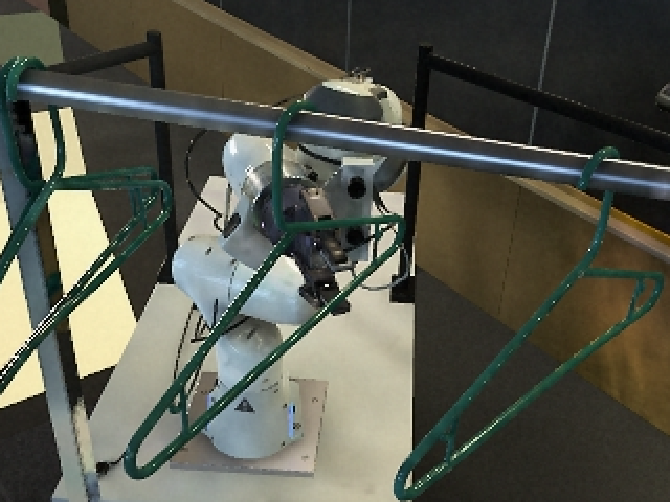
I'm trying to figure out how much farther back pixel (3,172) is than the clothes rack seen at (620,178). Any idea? 0.140 meters
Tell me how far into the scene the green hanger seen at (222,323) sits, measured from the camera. 0.635 meters
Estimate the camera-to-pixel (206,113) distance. 0.645 meters
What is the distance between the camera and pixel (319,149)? 1.014 meters
